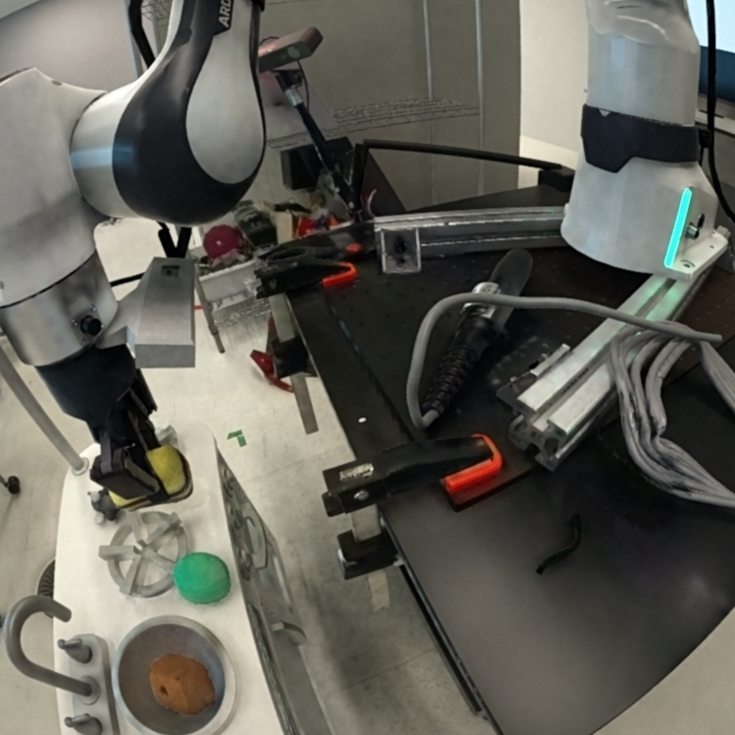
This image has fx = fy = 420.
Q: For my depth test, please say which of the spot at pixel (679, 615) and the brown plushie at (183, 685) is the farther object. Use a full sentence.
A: Between the spot at pixel (679, 615) and the brown plushie at (183, 685), the greater distance from the camera belongs to the brown plushie at (183, 685).
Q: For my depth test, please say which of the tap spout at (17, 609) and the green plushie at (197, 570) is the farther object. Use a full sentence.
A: Between the tap spout at (17, 609) and the green plushie at (197, 570), the greater distance from the camera belongs to the green plushie.
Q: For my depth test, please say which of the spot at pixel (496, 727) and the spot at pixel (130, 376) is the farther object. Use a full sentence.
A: Between the spot at pixel (496, 727) and the spot at pixel (130, 376), the greater distance from the camera belongs to the spot at pixel (130, 376).
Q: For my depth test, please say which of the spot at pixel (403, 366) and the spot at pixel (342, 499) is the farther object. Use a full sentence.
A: Between the spot at pixel (403, 366) and the spot at pixel (342, 499), the greater distance from the camera belongs to the spot at pixel (403, 366).
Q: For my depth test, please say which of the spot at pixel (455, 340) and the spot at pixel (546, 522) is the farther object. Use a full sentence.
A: Between the spot at pixel (455, 340) and the spot at pixel (546, 522), the greater distance from the camera belongs to the spot at pixel (455, 340).
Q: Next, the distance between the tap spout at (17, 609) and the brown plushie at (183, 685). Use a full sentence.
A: The vector from the tap spout at (17, 609) to the brown plushie at (183, 685) has a length of 19.3 centimetres.
